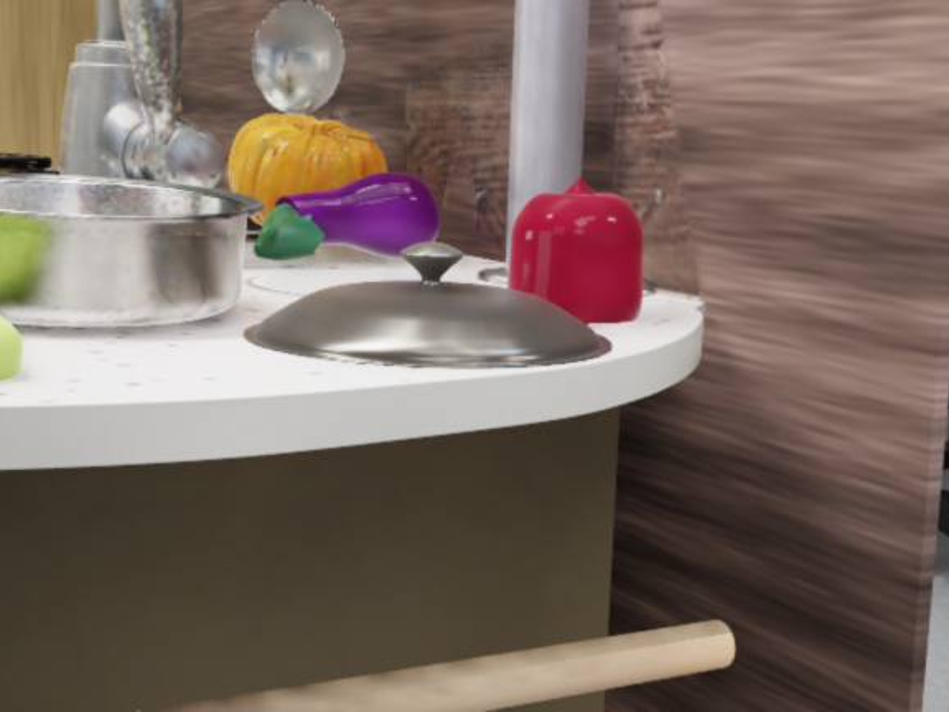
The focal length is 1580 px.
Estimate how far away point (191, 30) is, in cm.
91.1
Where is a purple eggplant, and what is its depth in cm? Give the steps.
Pixel: (399, 201)
Endpoints: (267, 217), (439, 214)
Size in the image = √((439 − 267)² + (217 − 214)²) = 172 px
Real size ≈ 6.7 cm
Depth = focal length × real size / size in the image = 1580 × 6.7 / 172 = 61.5 cm
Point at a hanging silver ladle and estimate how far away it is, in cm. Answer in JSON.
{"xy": [282, 55], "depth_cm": 69.2}
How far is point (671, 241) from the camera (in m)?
0.534
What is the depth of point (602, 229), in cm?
44.9
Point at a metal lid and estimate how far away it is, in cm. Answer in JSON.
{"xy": [462, 320], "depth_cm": 37.5}
